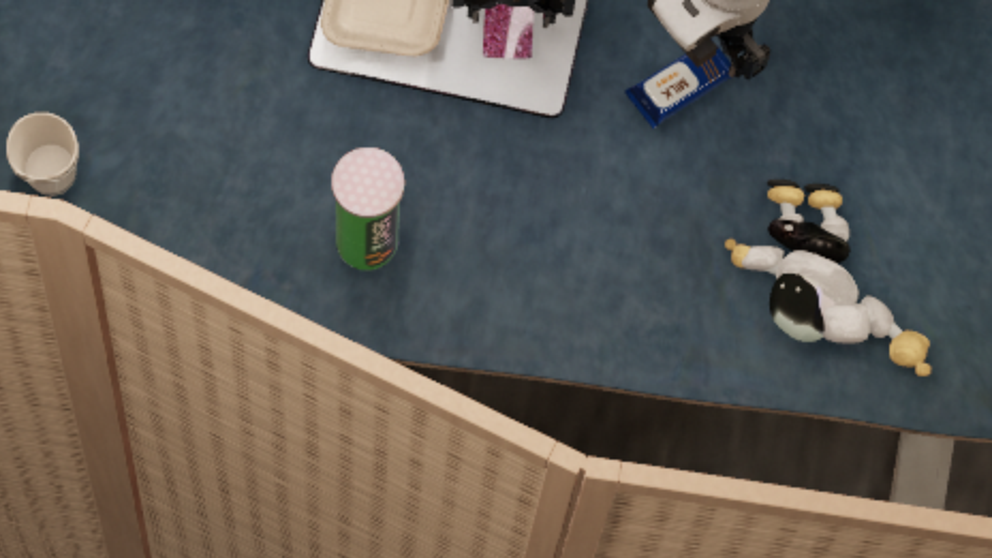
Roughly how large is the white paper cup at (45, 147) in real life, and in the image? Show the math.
Physical size ≈ 8.3 cm
Opposite edges: (6, 147), (76, 147)
Size in the image = 76 - 6 = 70 px
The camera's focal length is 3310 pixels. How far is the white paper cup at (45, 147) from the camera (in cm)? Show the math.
Depth = focal length · physical size / size in the image = 3310 · 8.3 / 70 = 392.5 cm
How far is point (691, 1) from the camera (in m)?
3.566
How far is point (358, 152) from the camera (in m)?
3.578
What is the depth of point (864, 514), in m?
2.653
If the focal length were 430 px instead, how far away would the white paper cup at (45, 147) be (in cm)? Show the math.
Depth = focal length · physical size / size in the image = 430 · 8.3 / 70 = 51.0 cm
